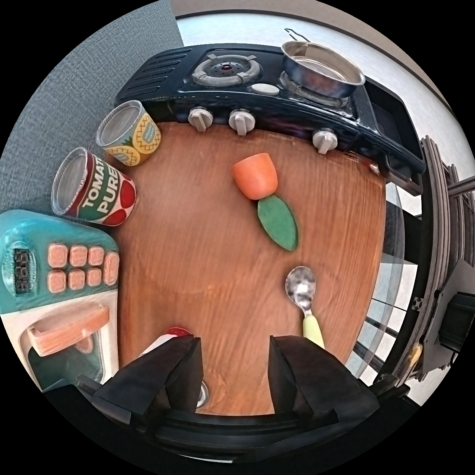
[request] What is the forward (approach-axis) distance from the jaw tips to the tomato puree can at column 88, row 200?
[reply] That'd be 0.034 m.
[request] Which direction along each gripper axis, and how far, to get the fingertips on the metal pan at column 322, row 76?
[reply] Measured from the fingertips in the gripper's frame, the metal pan at column 322, row 76 lies 0.079 m to the right, 0.203 m up and 0.010 m forward.
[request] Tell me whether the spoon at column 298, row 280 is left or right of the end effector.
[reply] It's right for the spoon at column 298, row 280.
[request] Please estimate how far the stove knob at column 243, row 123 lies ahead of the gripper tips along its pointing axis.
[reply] About 0.069 m, forward only.
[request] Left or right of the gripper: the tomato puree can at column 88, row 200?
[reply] left
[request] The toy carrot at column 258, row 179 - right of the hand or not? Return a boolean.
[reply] True
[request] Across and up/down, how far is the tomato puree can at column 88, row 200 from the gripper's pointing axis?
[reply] The gripper should go 0.127 m to the left and 0.089 m up.
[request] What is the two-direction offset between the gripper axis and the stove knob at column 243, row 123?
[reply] To center the stove knob at column 243, row 123 on the tool axis, the gripper moves 0.008 m to the right and 0.177 m up.
